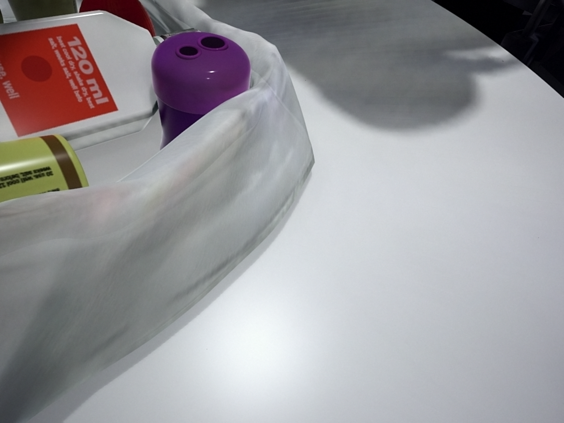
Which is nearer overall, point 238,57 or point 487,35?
point 238,57

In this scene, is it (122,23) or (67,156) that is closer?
(67,156)

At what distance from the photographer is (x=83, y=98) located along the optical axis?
0.182 meters

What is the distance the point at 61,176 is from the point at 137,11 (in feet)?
0.440

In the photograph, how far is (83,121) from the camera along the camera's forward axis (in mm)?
181

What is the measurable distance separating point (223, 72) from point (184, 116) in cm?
2.7

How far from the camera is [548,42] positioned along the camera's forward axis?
37.9 cm

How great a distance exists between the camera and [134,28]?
0.197 meters

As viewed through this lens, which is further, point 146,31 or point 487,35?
point 487,35

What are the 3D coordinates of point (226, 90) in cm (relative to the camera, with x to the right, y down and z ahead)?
(-2.4, -5.2, 17.0)

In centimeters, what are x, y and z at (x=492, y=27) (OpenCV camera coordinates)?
(27.1, -23.7, 50.9)

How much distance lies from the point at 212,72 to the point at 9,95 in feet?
0.285

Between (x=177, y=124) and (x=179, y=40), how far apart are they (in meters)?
0.036

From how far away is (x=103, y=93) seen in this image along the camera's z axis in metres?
0.186

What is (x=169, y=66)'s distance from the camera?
0.543 ft

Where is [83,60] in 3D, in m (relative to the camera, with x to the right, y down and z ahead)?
(-0.092, -0.070, 0.183)

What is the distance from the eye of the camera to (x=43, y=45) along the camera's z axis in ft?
0.577

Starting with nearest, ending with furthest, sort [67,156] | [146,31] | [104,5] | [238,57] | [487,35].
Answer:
[67,156] < [238,57] < [146,31] < [104,5] < [487,35]

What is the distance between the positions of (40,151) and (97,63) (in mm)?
60

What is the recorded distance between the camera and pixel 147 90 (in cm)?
19.7

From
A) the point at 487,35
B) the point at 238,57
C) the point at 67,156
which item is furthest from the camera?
the point at 487,35

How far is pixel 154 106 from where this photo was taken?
0.649 feet

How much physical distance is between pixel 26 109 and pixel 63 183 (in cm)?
4.6
